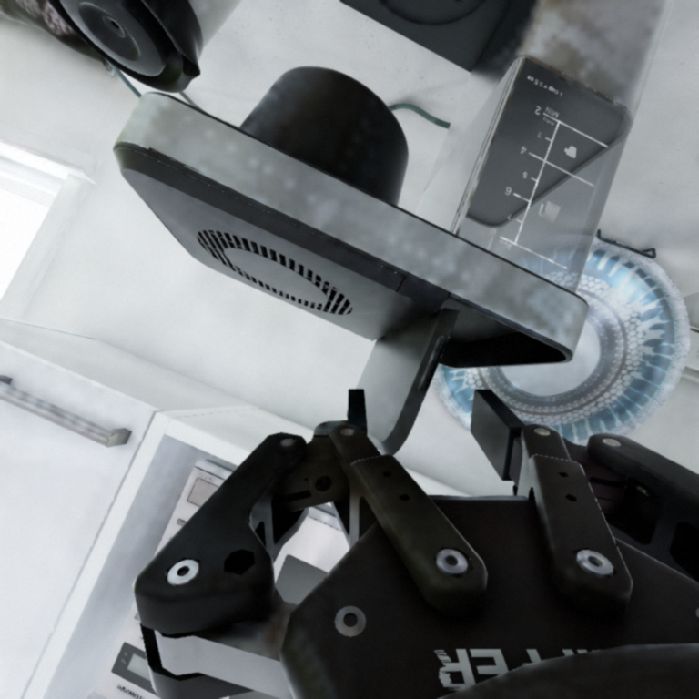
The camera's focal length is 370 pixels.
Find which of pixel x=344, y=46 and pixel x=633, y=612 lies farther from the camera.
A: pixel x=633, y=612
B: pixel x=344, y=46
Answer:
B
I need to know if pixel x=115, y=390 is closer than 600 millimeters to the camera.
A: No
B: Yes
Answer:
B
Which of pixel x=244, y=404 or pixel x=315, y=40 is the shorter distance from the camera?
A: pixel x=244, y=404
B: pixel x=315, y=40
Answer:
B
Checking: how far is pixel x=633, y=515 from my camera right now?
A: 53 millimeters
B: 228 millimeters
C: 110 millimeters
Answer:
C
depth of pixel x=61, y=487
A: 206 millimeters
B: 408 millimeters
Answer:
B
